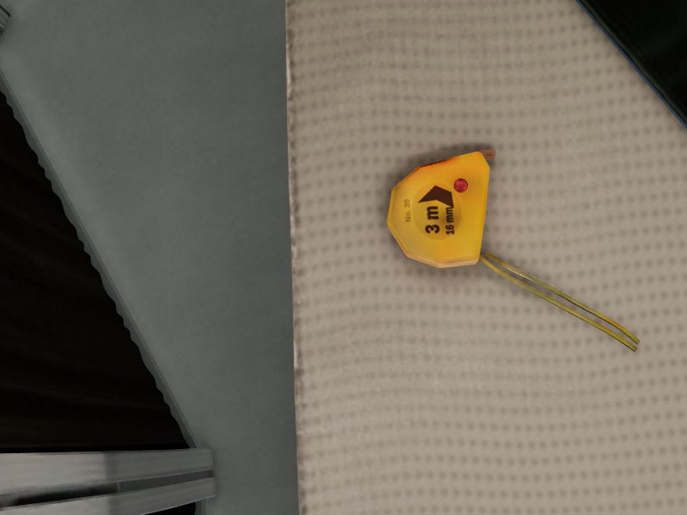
The black smartphone at (672, 19) is at a depth of 981 millimeters.
A string stretched from the black smartphone at (672, 19) to the orange tape measure at (435, 233) would measure 225 millimeters.
The depth at the orange tape measure at (435, 233) is 953 millimeters.
The point at (307, 44) is at a depth of 1005 millimeters.
From the camera's viewpoint, the farther of the point at (2, 190) and the point at (422, 186) is the point at (2, 190).
The camera is separated from the point at (552, 234) by 977 millimeters.
